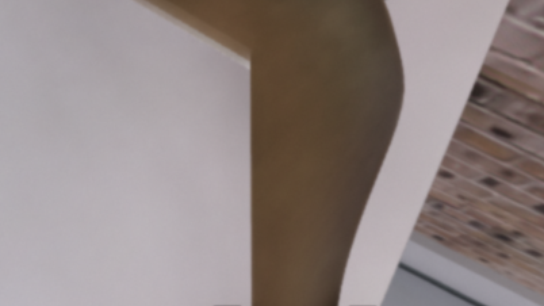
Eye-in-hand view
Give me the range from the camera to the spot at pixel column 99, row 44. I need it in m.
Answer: around 0.215m
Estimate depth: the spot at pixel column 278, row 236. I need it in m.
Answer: around 0.102m
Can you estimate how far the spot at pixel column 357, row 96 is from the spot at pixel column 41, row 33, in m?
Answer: around 0.180m
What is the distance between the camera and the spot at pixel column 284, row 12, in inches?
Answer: around 4.8in
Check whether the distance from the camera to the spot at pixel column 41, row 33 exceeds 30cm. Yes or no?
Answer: no
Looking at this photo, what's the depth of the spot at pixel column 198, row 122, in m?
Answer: around 0.205m
